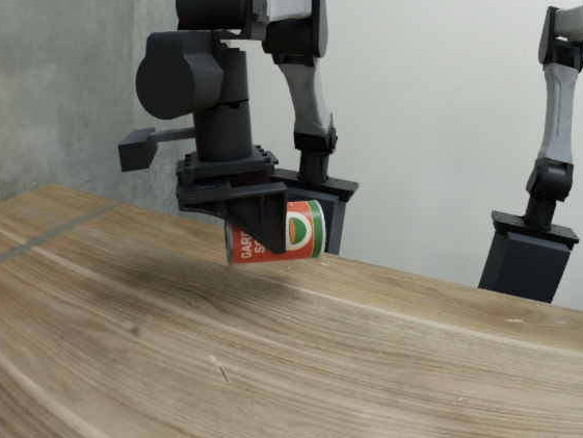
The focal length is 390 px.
- The spot at pixel (323, 122) is how far from the camera? Reply in plain English.
- Roughly 72.6 cm.
- From where this photo was taken, how far away is the spot at pixel (45, 43)? Reply in plain English.
- Approximately 64.1 cm.
- How far is the spot at pixel (25, 262) to the spot at pixel (8, 429)? Reply in plain English.
- I'd say 29.0 cm.
- I wonder if the spot at pixel (191, 70) is further away from the camera than the spot at pixel (25, 262). (yes/no)
- no
- So how far away from us is the spot at pixel (293, 214) in this picture? Reply in plain English.
- 41.0 cm or so.
- Please report the distance between the lens and the spot at pixel (8, 429). Reply in plain English.
- It's about 22.1 cm away.
- Estimate how far the spot at pixel (45, 43) lies from the spot at pixel (403, 391) in the physical scene. Reply in plain English.
- About 86.8 cm.
- What is the distance between the spot at pixel (323, 122) and the spot at pixel (191, 70), measured point to point? Reply in plain English.
- I get 48.7 cm.
